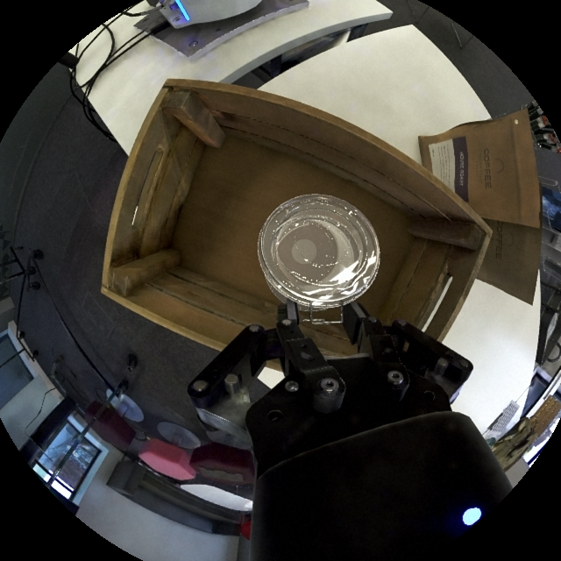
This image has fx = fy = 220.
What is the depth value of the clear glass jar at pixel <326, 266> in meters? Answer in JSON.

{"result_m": 0.146}

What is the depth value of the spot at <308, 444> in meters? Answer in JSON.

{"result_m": 0.052}

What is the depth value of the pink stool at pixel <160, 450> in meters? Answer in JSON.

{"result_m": 1.115}

